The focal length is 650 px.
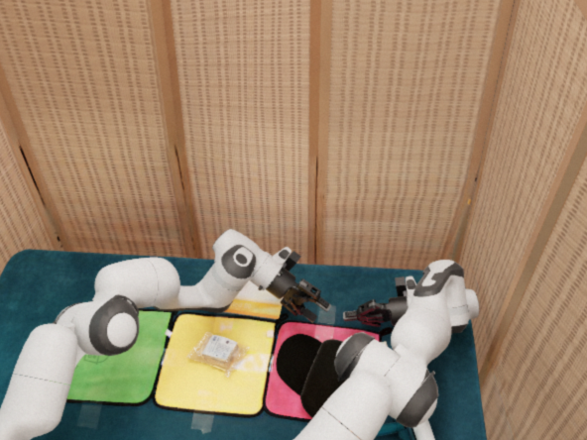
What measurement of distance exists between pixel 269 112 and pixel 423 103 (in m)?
0.42

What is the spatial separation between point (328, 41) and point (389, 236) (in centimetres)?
77.5

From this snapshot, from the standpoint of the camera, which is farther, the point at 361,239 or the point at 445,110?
the point at 361,239

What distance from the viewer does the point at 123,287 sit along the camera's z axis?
135.6cm

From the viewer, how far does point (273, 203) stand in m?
2.06

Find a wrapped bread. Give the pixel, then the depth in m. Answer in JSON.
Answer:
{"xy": [206, 350], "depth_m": 1.722}

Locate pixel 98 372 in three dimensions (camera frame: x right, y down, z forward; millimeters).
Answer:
(-522, 408, 1733)

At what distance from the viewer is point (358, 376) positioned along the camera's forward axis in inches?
47.15

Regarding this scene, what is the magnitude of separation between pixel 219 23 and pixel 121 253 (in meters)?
1.16

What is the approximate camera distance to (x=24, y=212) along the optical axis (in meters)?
2.21

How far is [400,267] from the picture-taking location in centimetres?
221.2

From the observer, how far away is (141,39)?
1816 mm

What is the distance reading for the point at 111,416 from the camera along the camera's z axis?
1.65 meters

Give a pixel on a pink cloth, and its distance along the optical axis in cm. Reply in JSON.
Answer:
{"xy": [290, 407], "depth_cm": 166.0}

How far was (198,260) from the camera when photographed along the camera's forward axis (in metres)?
1.98

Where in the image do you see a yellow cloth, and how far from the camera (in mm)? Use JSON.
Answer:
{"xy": [180, 384], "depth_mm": 1707}

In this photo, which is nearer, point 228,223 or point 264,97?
point 264,97

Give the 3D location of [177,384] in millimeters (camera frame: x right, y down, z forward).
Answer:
(-305, 433, 1707)

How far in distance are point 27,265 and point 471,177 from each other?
136.4cm

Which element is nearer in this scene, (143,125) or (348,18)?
(348,18)
